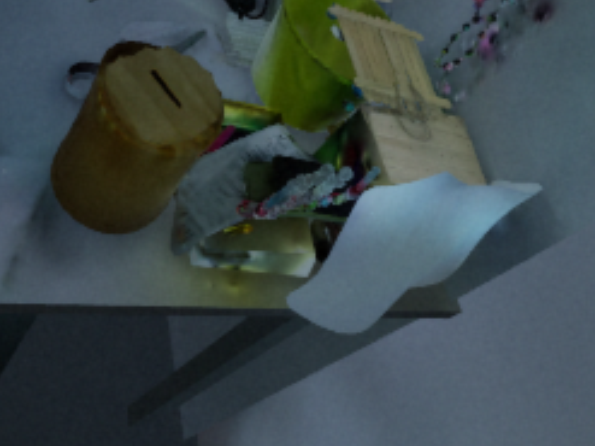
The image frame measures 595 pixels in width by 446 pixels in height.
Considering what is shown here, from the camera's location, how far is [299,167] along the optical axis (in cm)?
51.4

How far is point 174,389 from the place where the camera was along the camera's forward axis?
3.051 feet

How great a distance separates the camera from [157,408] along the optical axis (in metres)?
0.983

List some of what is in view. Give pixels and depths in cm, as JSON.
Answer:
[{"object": "round wooden container", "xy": [131, 177], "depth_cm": 39.7}]

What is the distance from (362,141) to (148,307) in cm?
23.4

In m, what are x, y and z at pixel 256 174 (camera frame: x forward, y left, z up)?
(0.509, 0.041, 0.043)

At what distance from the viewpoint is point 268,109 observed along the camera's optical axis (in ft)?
1.840

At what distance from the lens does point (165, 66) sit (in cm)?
40.7

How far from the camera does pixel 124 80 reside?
0.387 meters

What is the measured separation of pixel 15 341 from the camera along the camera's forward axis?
579 mm

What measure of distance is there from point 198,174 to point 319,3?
25.6 centimetres

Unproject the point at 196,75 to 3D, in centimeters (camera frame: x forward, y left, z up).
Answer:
(41.8, 7.6, 10.5)

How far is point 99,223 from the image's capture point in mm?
439
